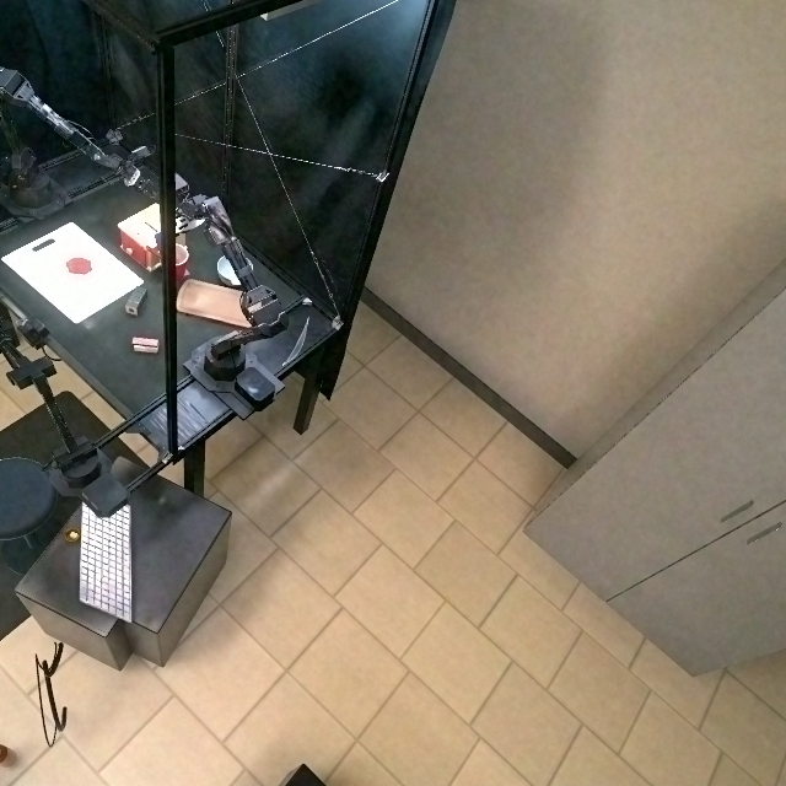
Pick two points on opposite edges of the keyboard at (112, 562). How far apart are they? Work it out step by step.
True size ≈ 14.2 cm
Edges: (80, 562), (131, 562)
Apparent size = 131 − 80 = 51 px
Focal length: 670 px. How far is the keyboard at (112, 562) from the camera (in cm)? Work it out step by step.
Depth = focal length × true size ÷ apparent size = 670 × 14.2 ÷ 51 = 186.5 cm
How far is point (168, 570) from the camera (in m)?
2.05
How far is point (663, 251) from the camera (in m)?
2.29
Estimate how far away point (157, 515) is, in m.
2.13
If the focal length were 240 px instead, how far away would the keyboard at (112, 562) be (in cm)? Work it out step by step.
Depth = focal length × true size ÷ apparent size = 240 × 14.2 ÷ 51 = 66.8 cm
